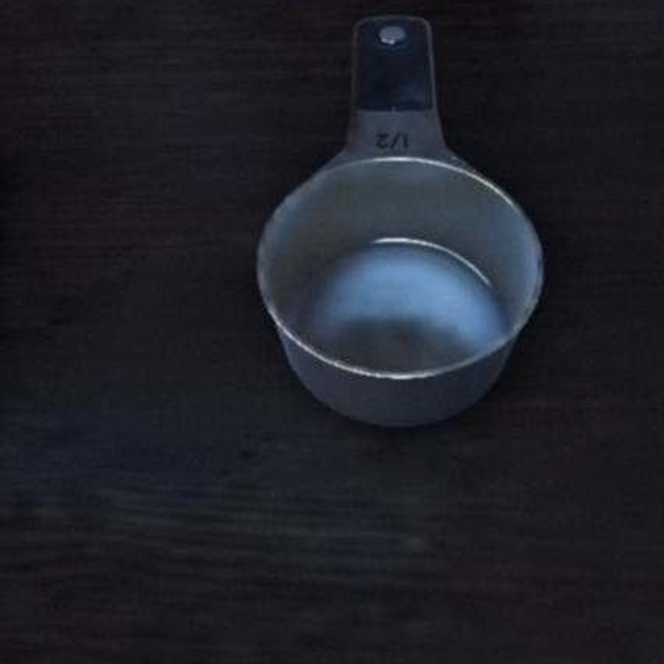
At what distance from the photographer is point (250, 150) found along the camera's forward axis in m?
0.268

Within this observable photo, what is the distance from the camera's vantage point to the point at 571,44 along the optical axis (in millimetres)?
292

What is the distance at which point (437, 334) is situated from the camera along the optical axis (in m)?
0.219

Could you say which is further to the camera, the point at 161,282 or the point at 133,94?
the point at 133,94

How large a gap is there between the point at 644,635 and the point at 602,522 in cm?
2.6

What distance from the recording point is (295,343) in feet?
0.610

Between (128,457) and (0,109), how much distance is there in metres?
0.164

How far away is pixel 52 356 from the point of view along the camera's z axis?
224mm

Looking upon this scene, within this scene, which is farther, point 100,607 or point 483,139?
point 483,139

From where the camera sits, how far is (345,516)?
0.193 metres

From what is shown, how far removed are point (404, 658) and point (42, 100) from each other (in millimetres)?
238

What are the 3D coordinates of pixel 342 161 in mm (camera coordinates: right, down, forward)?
(3, -49, 213)

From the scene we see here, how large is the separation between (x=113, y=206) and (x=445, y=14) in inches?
6.29

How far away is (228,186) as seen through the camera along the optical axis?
258 millimetres

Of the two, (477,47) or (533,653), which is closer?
(533,653)

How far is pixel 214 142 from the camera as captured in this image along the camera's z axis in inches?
10.67

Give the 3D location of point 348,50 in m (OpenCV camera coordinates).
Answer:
(0.007, -0.113, 0.297)
